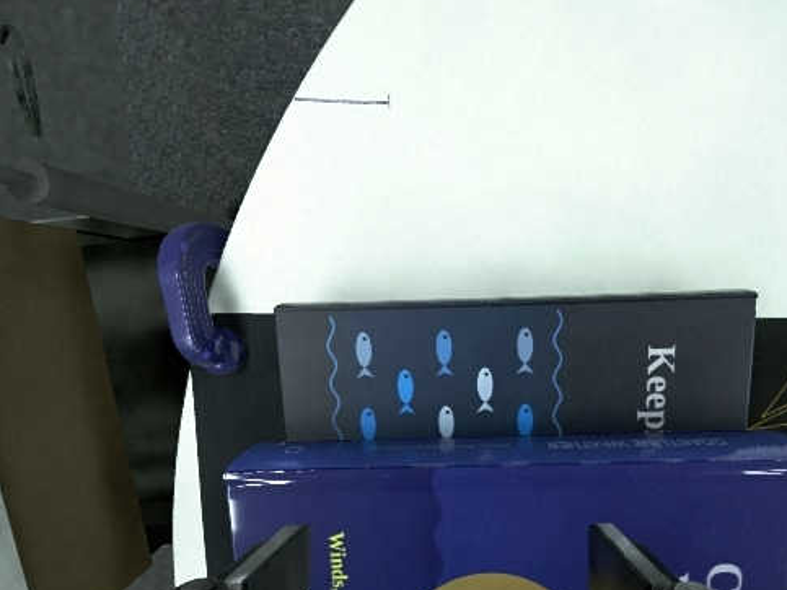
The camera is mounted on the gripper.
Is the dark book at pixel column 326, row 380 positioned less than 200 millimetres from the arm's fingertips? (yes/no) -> Yes.
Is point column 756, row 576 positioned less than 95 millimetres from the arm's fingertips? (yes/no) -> No.
